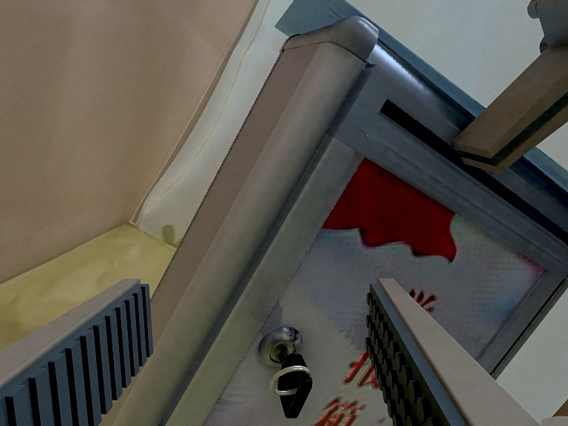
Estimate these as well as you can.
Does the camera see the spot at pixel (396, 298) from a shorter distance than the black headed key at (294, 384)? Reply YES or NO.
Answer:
YES
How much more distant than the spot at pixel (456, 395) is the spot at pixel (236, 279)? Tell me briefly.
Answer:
Just about 110 millimeters.
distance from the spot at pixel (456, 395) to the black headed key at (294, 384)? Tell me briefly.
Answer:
114 millimeters
